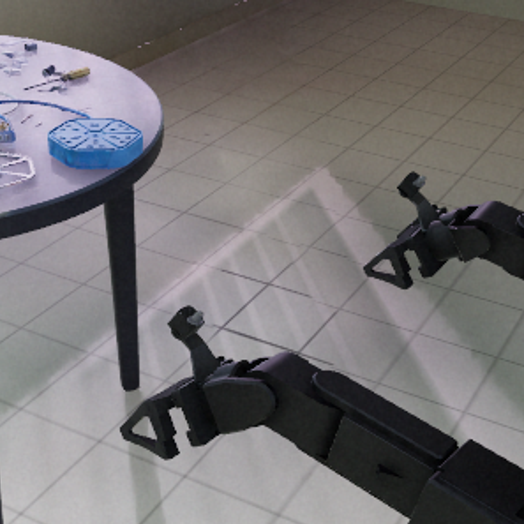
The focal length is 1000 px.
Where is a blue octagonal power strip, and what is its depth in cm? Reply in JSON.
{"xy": [67, 138], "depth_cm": 157.3}
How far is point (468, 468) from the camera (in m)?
0.89
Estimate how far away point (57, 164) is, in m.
1.56
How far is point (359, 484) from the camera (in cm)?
95.8
